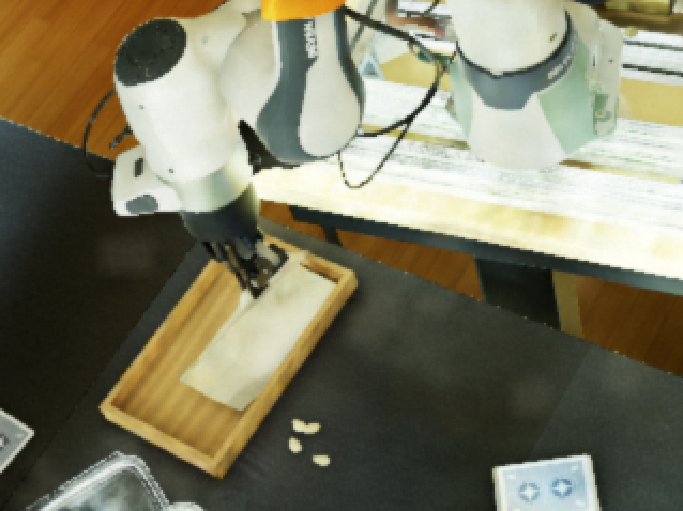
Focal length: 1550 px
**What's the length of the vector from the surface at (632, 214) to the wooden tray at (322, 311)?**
0.35 meters.

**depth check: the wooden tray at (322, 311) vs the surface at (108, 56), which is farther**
The surface at (108, 56).

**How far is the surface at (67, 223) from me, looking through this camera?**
1.86 meters.

